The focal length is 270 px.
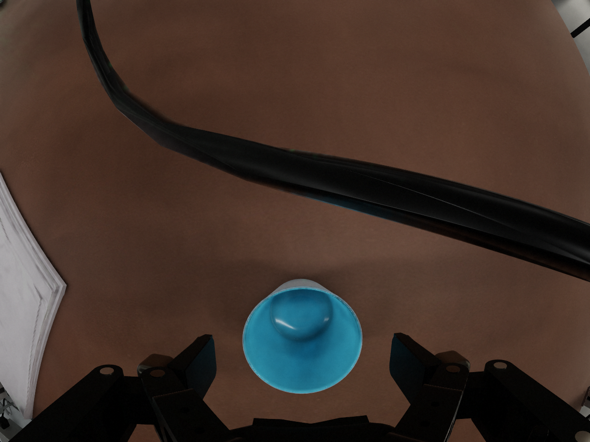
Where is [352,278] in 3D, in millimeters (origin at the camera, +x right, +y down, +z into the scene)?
(52, 52, 235)

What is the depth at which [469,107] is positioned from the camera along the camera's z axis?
244mm

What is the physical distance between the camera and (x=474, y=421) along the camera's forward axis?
0.064 m

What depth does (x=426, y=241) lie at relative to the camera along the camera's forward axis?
236 millimetres

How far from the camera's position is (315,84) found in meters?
0.245

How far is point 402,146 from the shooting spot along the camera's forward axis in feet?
0.792

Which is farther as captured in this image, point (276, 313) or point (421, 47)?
point (421, 47)

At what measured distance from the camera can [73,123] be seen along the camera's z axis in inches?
9.71

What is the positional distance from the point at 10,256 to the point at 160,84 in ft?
1.075

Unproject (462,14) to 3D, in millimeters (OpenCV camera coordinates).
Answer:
(240, -297, 253)

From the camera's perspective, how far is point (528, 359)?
0.226 meters

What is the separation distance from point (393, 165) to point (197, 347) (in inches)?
8.70

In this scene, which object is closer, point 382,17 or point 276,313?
point 276,313

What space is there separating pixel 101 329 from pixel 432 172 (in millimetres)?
393

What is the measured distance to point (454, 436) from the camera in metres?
0.222

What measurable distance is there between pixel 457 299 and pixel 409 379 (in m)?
0.184
